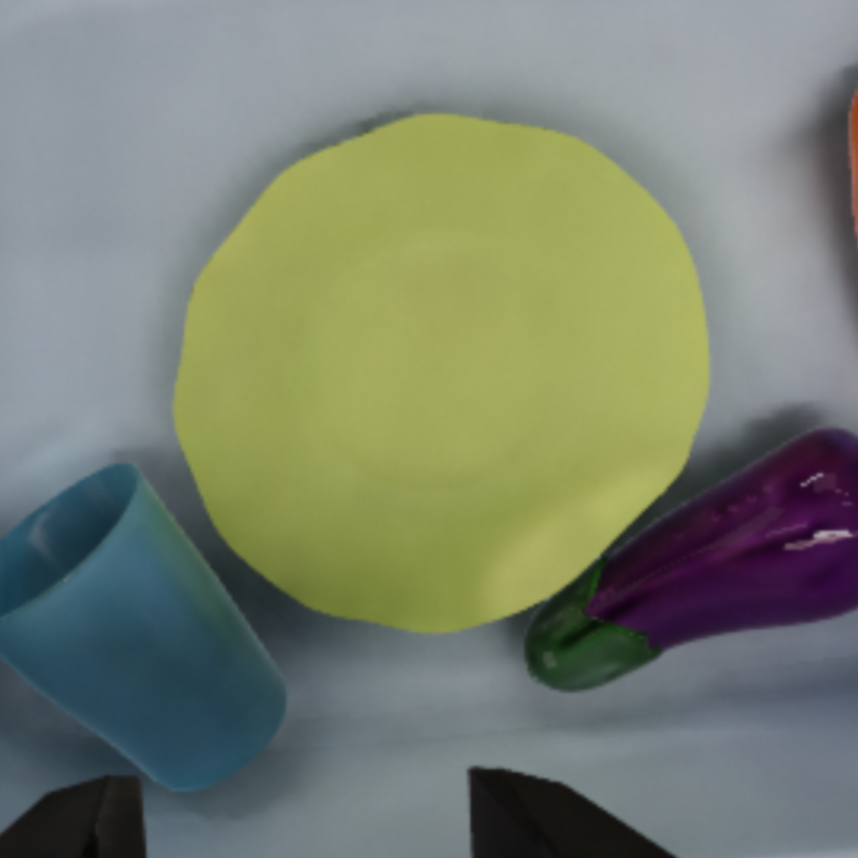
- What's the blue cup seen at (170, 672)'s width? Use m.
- 0.033 m
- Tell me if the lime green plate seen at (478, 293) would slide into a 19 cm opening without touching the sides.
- yes
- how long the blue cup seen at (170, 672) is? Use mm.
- 55 mm
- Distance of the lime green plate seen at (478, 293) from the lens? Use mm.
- 254 mm
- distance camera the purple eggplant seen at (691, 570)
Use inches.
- 9.9 in
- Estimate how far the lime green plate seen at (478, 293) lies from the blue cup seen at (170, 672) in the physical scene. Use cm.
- 7.8 cm
